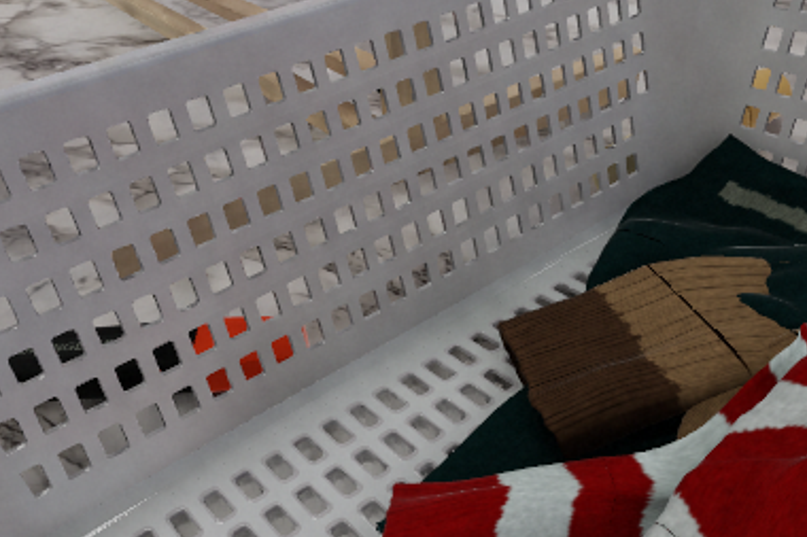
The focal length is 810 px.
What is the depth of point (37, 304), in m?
0.308
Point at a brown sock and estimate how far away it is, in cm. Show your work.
Location: (693, 330)
Edge pixels: (531, 403), (759, 314)
Size in pixels = √((759 - 531)² + (403 - 314)²) = 245 px
Physical size ≈ 6.7 cm
Distance = focal length × physical size / size in pixels = 810 × 6.7 / 245 = 22.2 cm
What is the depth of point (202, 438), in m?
0.224
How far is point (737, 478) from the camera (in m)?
0.159
